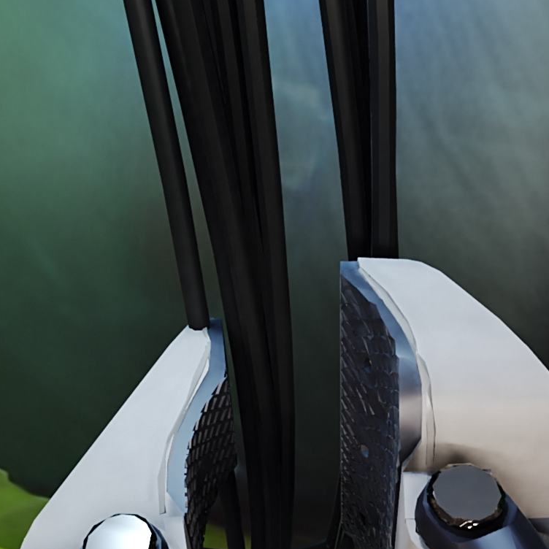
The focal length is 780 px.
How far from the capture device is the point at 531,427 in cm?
8.5

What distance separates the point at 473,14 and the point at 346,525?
0.15 meters

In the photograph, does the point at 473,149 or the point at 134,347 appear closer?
the point at 473,149

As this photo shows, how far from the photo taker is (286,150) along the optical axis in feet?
0.76

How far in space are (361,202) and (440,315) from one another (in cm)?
2.6

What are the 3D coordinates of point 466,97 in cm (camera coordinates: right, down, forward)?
(5.4, -4.9, 22.0)

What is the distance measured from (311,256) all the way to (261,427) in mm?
114

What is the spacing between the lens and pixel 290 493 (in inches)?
5.40

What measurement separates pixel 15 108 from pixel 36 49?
19 millimetres

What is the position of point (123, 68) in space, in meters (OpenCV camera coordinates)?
(-0.044, -0.060, 0.233)

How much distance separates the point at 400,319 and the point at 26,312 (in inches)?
7.40

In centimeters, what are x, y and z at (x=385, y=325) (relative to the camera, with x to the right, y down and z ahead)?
(1.3, 0.6, 9.1)

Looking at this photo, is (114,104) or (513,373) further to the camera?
(114,104)

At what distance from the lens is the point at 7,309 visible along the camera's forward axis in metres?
0.25

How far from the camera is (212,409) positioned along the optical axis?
10.9 centimetres

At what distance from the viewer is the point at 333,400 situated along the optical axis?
24.5cm

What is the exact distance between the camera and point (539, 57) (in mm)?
216

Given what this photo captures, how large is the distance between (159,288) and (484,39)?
4.69 inches

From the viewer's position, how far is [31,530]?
0.09 meters

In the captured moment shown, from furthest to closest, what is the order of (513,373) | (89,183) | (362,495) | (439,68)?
1. (89,183)
2. (439,68)
3. (362,495)
4. (513,373)

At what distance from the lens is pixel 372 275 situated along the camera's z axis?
9.8cm

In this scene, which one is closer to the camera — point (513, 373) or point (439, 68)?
point (513, 373)

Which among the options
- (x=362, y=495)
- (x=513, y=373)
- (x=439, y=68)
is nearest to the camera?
(x=513, y=373)
